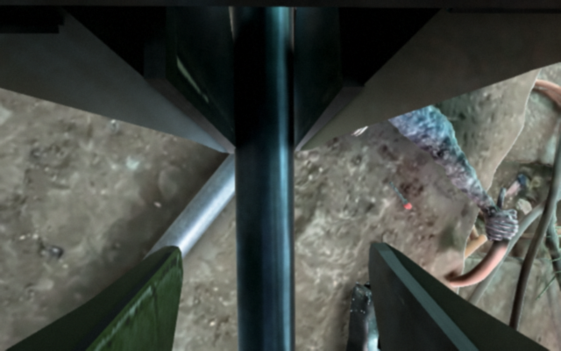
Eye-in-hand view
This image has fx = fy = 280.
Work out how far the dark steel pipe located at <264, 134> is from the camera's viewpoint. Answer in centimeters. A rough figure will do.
8 centimeters.
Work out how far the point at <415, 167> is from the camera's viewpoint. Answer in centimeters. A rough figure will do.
24 centimeters.
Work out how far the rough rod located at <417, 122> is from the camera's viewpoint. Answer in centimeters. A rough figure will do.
20 centimeters.
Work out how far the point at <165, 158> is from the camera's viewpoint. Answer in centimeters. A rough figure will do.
21 centimeters.
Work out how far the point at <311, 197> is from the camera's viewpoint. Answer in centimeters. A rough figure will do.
23 centimeters.
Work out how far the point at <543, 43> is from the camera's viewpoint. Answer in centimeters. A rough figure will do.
3 centimeters.
